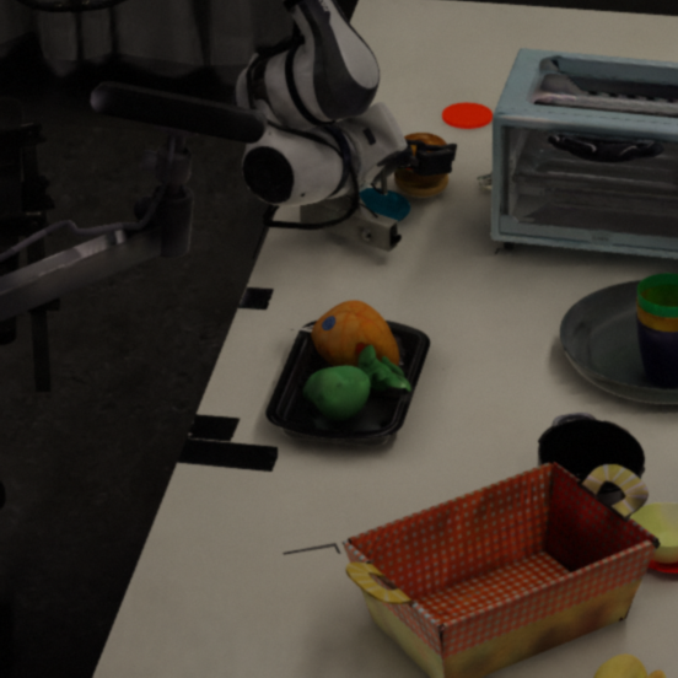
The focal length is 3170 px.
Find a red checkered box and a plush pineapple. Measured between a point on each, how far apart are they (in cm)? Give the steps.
Red checkered box: at (479, 614), depth ≈ 308.4 cm
Plush pineapple: at (356, 339), depth ≈ 359.0 cm
Difference across the image ≈ 31.1 cm
Depth difference = 359.0 - 308.4 = 50.6 cm
Distance = sqrt(difference across the image^2 + depth difference^2) = sqrt(31.1^2 + 50.6^2) = 59.4 cm
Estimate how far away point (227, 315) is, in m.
5.241
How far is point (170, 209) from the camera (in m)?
3.183
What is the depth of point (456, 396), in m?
3.607
